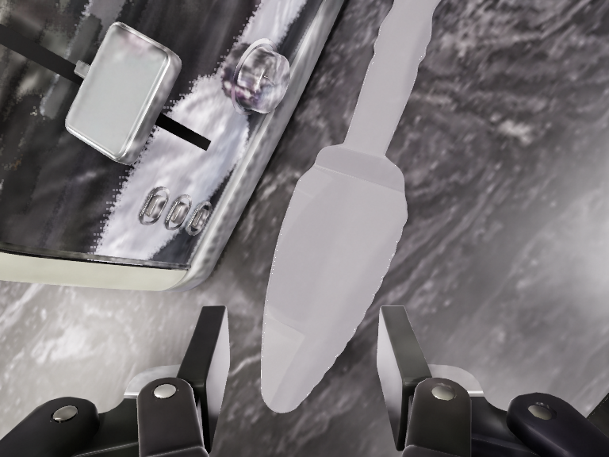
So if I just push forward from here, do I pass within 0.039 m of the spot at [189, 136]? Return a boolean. false
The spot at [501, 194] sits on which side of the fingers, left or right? right
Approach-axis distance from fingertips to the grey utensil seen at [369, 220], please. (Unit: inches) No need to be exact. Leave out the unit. 4
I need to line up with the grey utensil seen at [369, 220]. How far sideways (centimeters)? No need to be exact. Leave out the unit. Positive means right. +3
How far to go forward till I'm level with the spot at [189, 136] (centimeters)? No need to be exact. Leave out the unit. 6
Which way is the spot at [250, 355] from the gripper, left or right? left
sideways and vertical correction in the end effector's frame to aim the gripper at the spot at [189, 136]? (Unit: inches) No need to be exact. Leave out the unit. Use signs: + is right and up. (-2, +2)
